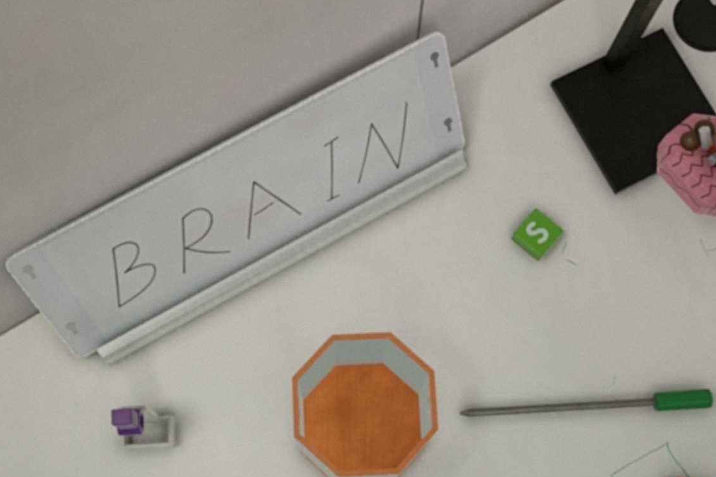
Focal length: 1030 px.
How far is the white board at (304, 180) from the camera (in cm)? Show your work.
Actual span ≈ 35.2 cm
Edge pixels: (45, 317), (456, 101)
Span in pixels = sqrt((456 - 45)^2 + (317 - 101)^2) = 464 px
Depth = focal length * actual span / span in pixels = 1030 * 35.2 / 464 = 78.1 cm
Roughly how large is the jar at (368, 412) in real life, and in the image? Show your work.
Actual span ≈ 9.9 cm
Edge pixels: (309, 358), (416, 456)
Span in pixels = sqrt((416 - 309)^2 + (456 - 358)^2) = 145 px
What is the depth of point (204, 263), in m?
0.79
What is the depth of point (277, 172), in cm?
76.4
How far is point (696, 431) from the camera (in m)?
0.81
